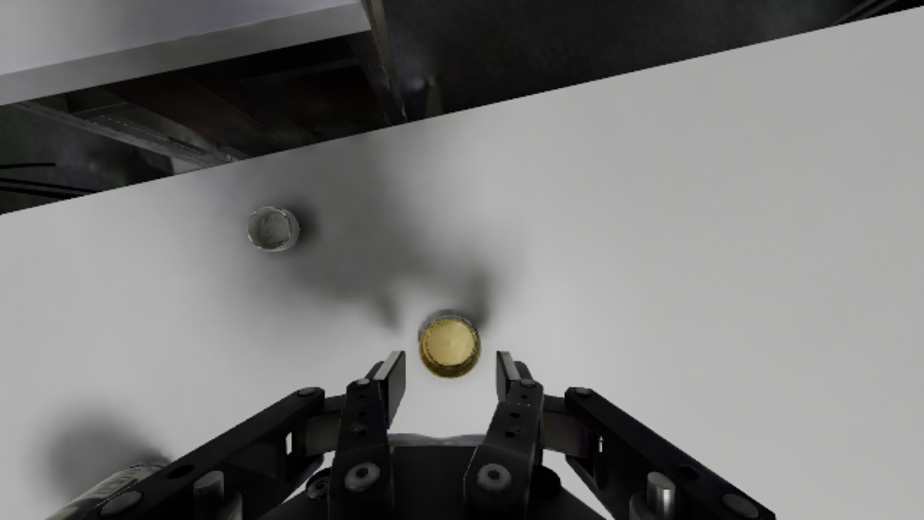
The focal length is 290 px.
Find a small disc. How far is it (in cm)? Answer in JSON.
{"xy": [443, 343], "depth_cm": 19.9}
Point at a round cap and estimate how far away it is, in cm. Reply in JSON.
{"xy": [262, 226], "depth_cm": 19.4}
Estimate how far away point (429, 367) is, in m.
0.190
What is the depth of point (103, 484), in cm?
18.1
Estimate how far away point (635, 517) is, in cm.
6.6
